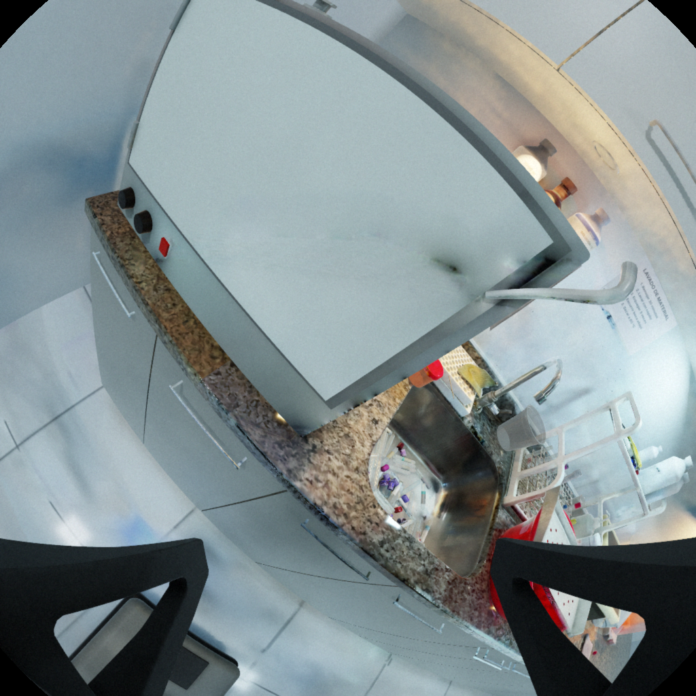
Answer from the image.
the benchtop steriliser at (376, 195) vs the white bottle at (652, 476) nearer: The benchtop steriliser.
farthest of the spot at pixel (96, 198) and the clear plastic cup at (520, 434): The clear plastic cup at (520, 434).
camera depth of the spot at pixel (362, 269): 26 centimeters.
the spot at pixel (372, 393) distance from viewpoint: 33 centimeters.
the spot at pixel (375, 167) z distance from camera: 21 centimeters.
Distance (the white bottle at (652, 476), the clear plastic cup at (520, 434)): 43 centimeters.
